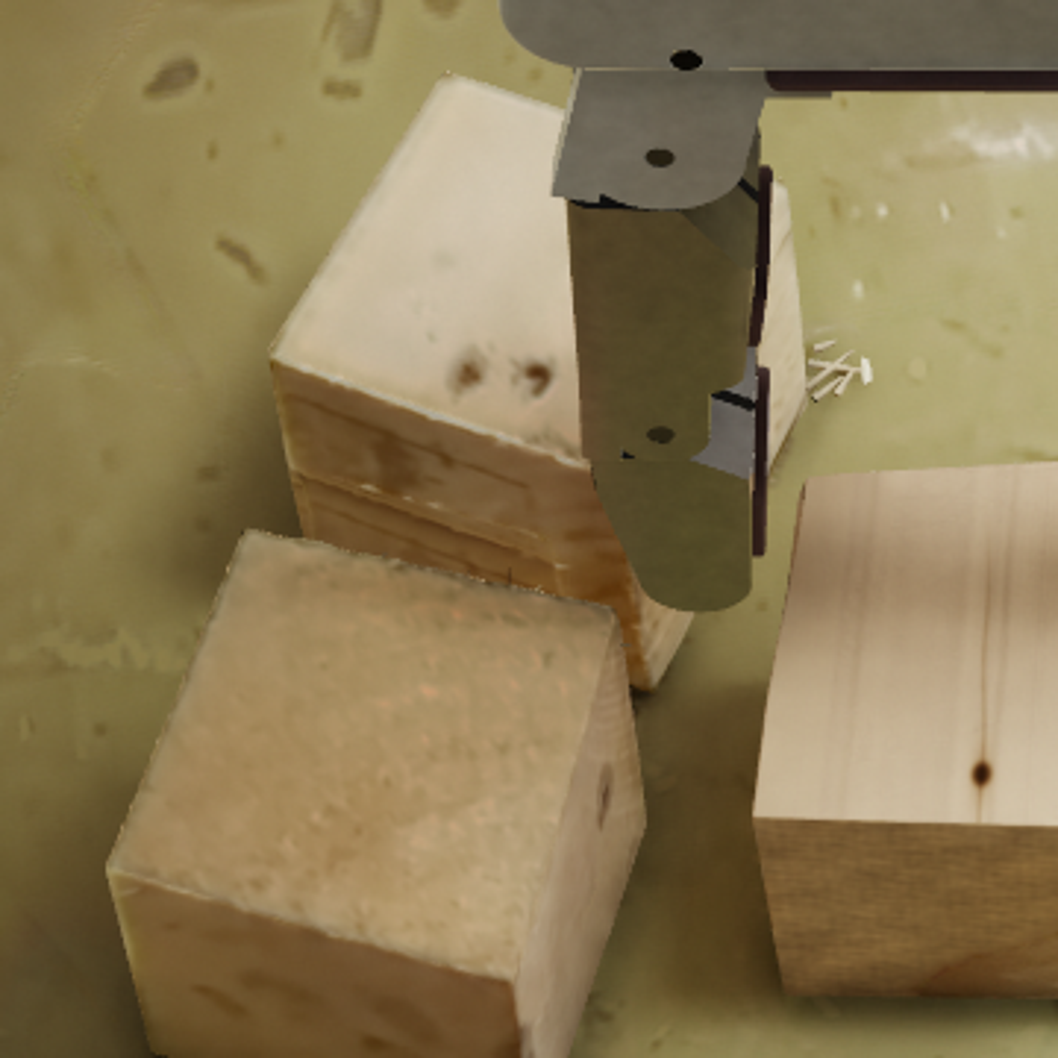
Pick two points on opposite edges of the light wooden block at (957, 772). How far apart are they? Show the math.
True size ≈ 10.6 cm
Opposite edges: (953, 998), (963, 467)
Size in pixels = √((963 − 953)² + (998 − 467)²) = 531 px
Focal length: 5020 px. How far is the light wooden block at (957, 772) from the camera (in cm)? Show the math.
Depth = focal length × true size ÷ size in pixels = 5020 × 10.6 ÷ 531 = 100.2 cm
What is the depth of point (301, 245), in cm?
109.0
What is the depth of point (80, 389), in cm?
107.1
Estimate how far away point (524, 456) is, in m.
0.973
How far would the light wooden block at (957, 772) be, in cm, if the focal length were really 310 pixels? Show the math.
Depth = focal length × true size ÷ size in pixels = 310 × 10.6 ÷ 531 = 6.2 cm
